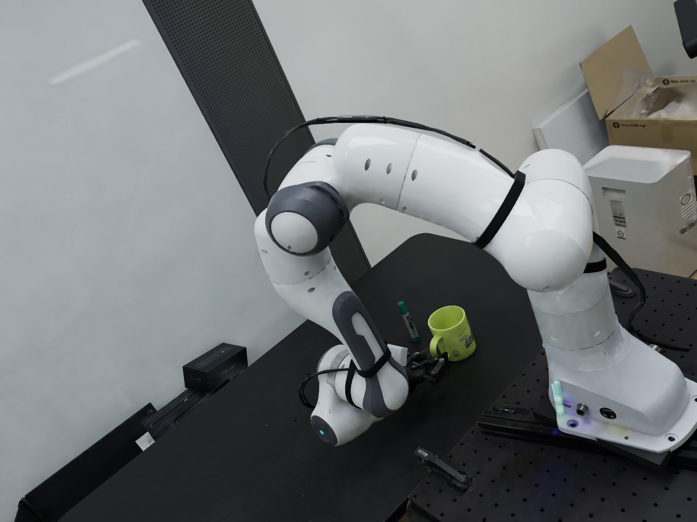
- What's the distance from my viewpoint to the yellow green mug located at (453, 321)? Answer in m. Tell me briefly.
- It's 1.41 m away.
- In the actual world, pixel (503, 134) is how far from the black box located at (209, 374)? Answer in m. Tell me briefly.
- 1.60 m or so.
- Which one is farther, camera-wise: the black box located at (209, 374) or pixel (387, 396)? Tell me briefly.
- I think the black box located at (209, 374).
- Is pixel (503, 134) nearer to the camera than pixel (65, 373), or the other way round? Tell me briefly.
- It's pixel (65, 373).
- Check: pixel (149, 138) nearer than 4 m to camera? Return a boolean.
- True
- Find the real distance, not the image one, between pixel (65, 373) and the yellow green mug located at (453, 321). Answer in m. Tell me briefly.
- That's roughly 1.19 m.
